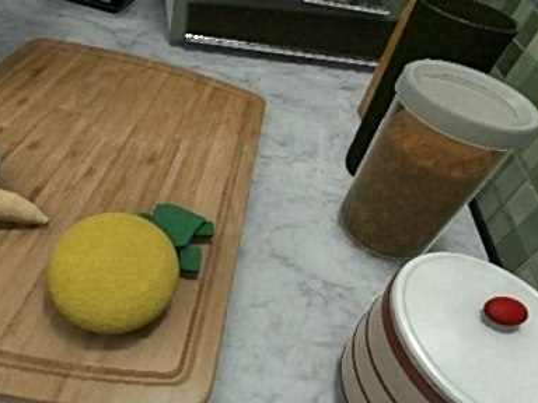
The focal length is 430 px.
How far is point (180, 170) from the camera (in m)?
0.397
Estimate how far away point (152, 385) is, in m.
0.250
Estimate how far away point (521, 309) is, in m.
0.215
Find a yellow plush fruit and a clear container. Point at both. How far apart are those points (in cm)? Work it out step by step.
Yellow plush fruit: at (126, 262), depth ≈ 25.9 cm
Clear container: at (422, 174), depth ≈ 31.4 cm
Offset across the image ≈ 21.4 cm
Depth offset = 31.4 - 25.9 = 5.5 cm
Straight-line distance = √(offset across the image² + depth offset²) = √(21.4² + 5.5²) = 22.1 cm
